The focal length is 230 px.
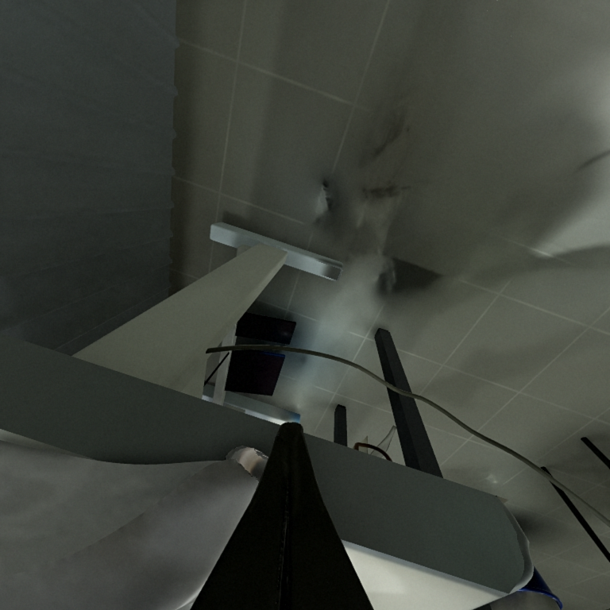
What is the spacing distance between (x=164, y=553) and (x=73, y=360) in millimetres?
107

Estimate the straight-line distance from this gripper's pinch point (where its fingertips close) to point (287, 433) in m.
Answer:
0.011

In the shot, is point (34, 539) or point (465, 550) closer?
point (34, 539)

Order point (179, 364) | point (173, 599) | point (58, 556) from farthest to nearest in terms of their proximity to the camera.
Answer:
1. point (179, 364)
2. point (173, 599)
3. point (58, 556)

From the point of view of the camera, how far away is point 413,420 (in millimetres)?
540

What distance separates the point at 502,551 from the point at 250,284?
0.445m

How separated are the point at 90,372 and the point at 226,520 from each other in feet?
0.339

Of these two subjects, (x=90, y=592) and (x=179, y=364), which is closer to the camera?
(x=90, y=592)

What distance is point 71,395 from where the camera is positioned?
0.111 m

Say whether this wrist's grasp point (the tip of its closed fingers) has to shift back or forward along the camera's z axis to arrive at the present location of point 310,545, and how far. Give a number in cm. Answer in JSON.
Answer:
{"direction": "back", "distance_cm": 4.4}

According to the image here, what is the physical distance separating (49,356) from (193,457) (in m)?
0.099

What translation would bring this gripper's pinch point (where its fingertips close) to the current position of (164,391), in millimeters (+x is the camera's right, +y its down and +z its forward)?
(-71, -3, 36)

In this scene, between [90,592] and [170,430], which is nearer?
[90,592]

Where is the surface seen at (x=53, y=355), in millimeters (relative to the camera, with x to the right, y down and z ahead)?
(-137, 27, 126)

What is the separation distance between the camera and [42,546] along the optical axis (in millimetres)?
69

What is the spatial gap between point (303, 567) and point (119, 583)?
0.270ft

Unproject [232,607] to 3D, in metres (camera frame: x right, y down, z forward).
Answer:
(-0.012, 0.048, 0.037)

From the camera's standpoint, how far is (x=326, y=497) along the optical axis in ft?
0.347

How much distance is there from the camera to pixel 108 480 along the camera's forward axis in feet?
0.277

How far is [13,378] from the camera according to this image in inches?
4.35

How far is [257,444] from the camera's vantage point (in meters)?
0.117

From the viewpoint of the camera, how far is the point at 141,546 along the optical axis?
0.249ft

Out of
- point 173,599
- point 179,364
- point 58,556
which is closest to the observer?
point 58,556

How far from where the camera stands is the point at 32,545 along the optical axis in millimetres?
69

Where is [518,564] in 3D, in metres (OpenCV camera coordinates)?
(0.097, 0.118, 0.105)

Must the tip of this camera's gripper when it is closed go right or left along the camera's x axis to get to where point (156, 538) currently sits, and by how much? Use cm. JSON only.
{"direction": "left", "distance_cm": 4.4}
